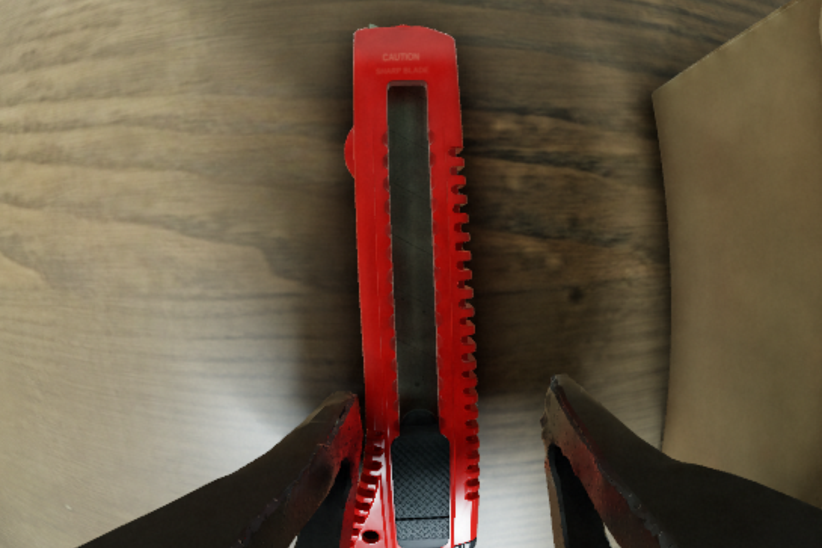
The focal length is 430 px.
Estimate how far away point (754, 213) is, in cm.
6.6
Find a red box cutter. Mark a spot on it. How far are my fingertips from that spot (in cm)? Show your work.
Where the fingertips would meet: pixel (453, 408), depth: about 8.9 cm
Red box cutter: pixel (418, 406), depth: about 9.2 cm
Forward = object depth - fingertip depth = 9.2 - 8.9 = 0.3 cm
Right of the fingertips: about -0.8 cm
Down from the fingertips: about 0.1 cm
Total distance = sqrt(forward^2 + right^2 + down^2) = sqrt(0.3^2 + (-0.8)^2 + 0.1^2) = 0.9 cm
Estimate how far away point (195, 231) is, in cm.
10.0
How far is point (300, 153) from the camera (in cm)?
10.0
